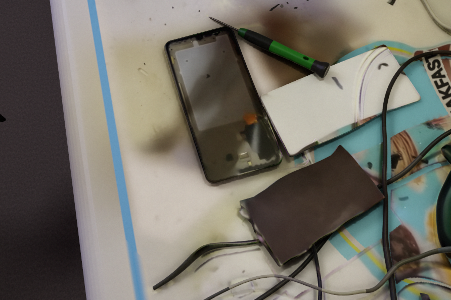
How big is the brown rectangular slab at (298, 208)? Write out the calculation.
Physical size ≈ 12.1 cm
Edges: (257, 237), (360, 166)
Size in pixels = √((360 − 257)² + (237 − 166)²) = 125 px
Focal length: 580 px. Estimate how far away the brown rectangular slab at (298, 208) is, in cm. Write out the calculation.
Distance = focal length × physical size / size in pixels = 580 × 12.1 / 125 = 56.1 cm
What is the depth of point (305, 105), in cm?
58.7
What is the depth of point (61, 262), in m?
1.236
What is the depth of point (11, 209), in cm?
129.1
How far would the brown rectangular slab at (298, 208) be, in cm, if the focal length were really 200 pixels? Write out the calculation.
Distance = focal length × physical size / size in pixels = 200 × 12.1 / 125 = 19.4 cm
